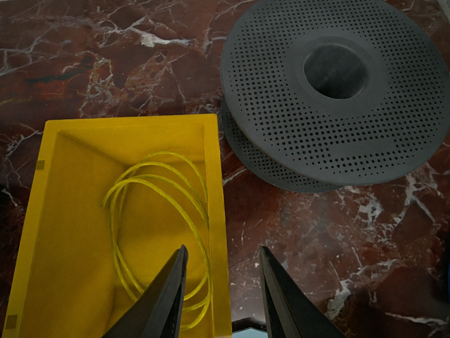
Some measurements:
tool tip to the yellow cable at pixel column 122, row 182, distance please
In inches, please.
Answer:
roughly 3.9 in
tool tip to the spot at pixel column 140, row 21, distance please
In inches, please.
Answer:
roughly 12.4 in
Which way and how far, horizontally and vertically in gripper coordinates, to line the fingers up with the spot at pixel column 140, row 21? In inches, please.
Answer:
left 4.3 in / up 6.5 in
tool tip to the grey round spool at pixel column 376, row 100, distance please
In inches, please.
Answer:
roughly 6.7 in
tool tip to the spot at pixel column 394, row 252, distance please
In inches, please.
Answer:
roughly 7.9 in
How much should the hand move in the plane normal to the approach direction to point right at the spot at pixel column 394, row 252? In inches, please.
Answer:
right 7.0 in / down 2.8 in
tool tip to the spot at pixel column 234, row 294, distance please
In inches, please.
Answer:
roughly 4.1 in
